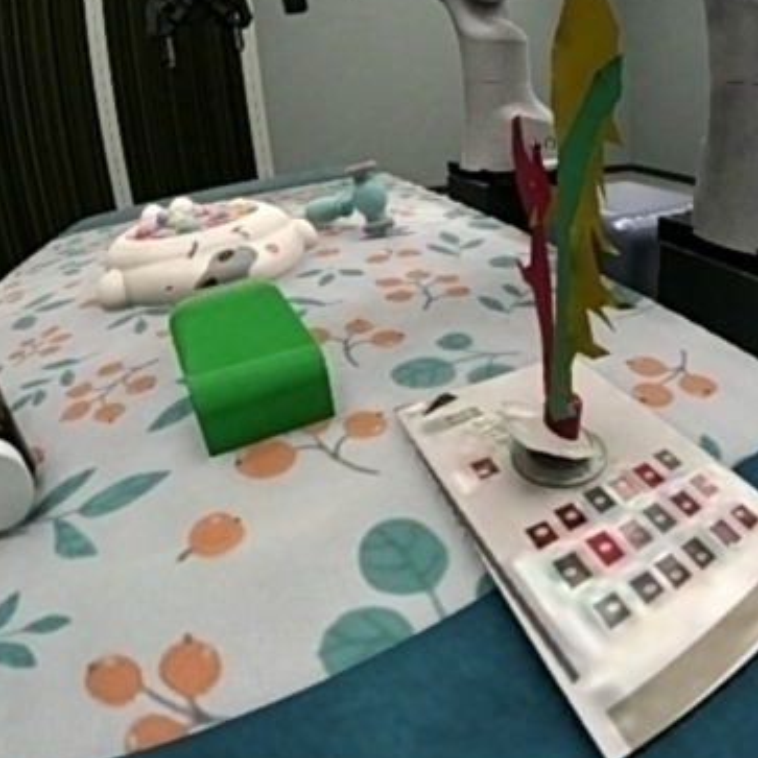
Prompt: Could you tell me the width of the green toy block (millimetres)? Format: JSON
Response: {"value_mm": 65}

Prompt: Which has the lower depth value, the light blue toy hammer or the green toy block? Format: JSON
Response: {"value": "green toy block"}

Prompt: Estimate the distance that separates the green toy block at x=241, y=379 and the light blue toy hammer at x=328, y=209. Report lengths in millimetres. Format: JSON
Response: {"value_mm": 390}

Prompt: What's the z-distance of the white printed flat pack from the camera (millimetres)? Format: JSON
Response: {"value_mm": 154}

